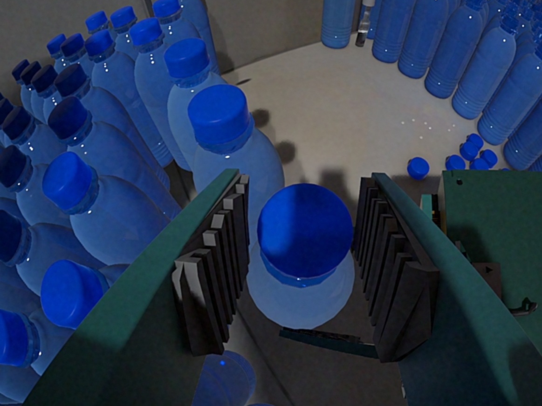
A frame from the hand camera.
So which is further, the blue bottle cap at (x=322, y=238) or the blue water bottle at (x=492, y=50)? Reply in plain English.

That would be the blue water bottle.

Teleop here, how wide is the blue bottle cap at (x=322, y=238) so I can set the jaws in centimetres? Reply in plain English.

Maybe 2.7 cm.

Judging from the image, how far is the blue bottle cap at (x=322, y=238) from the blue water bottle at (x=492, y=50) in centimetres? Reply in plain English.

Around 40.1 cm, point to point.

